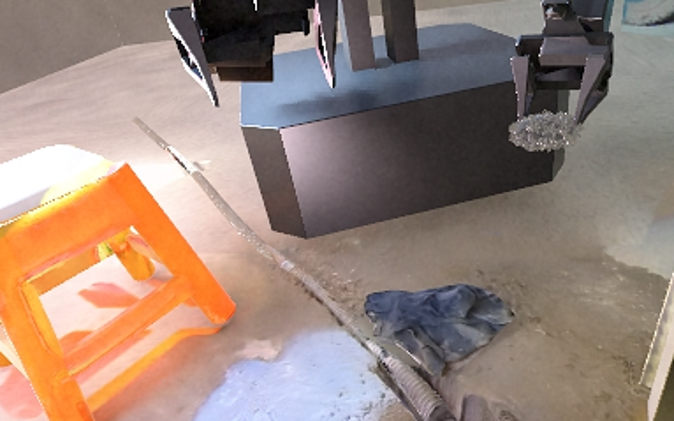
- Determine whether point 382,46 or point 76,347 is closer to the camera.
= point 76,347
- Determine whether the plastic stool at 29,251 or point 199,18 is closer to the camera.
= point 199,18
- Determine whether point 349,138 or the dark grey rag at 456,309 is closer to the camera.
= dark grey rag at 456,309
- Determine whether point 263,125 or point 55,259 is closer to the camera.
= point 55,259
